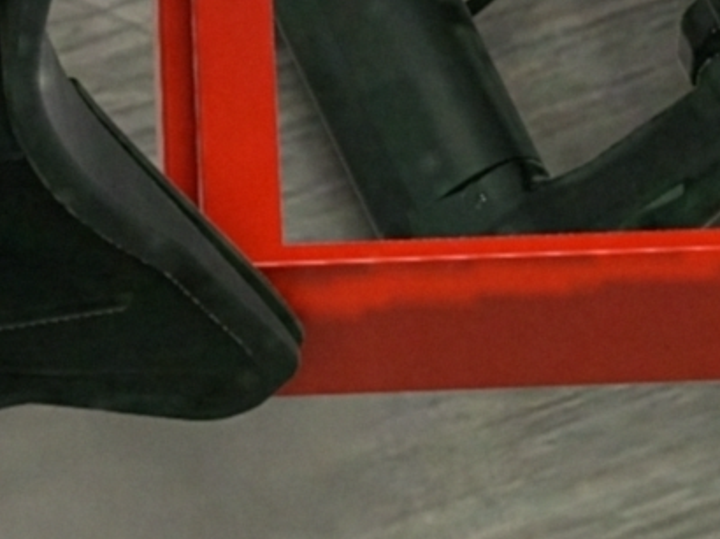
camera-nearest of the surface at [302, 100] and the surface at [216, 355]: the surface at [216, 355]
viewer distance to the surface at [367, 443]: 40.3in
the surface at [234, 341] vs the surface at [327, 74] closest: the surface at [234, 341]
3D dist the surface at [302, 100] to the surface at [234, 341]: 9.0in
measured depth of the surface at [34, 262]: 31.8in
